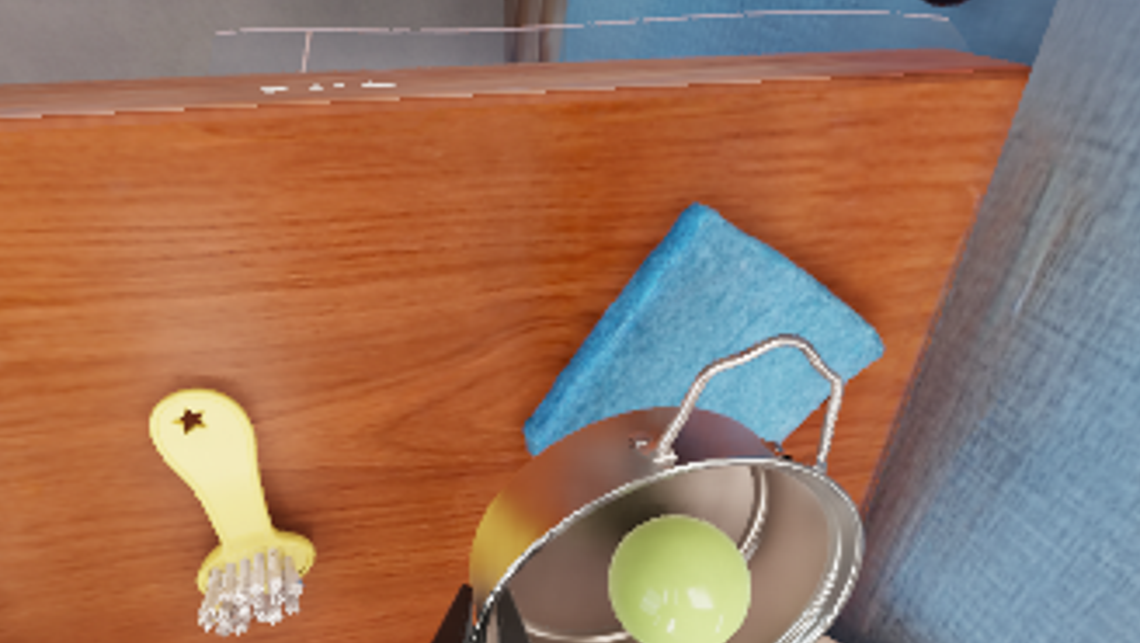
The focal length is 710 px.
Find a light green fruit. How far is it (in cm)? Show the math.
Location: (672, 592)
Opposite edges: (629, 535), (729, 636)
Size in pixels = √((729 - 629)² + (636 - 535)²) = 142 px
Real size ≈ 3.2 cm
Distance from the camera = focal length × real size / size in pixels = 710 × 3.2 / 142 = 16.0 cm
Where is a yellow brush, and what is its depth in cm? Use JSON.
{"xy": [272, 571], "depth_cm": 24.5}
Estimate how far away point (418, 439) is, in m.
0.26
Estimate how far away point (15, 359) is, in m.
0.21
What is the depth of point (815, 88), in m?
0.23
